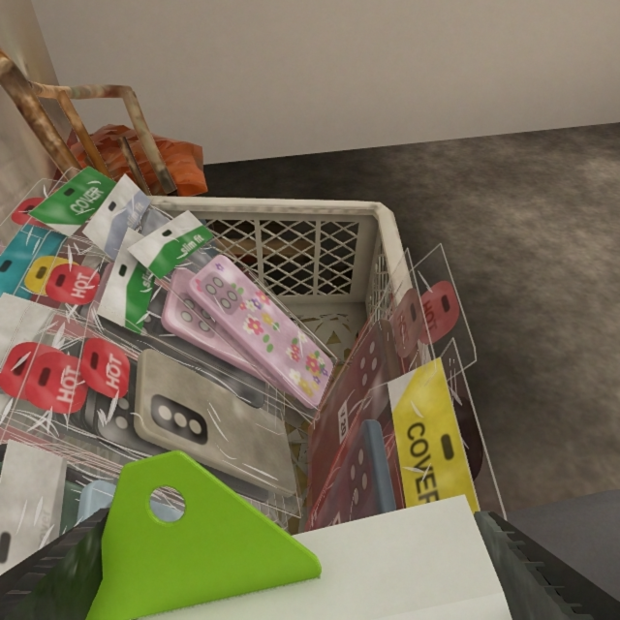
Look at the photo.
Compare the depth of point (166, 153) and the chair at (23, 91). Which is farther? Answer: point (166, 153)
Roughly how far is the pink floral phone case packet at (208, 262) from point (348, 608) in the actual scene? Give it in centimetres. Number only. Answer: 41.8
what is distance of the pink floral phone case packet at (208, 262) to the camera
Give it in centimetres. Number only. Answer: 46.8
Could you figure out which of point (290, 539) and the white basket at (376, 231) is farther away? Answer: white basket at (376, 231)
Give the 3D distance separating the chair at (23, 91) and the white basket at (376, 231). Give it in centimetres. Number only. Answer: 39.0
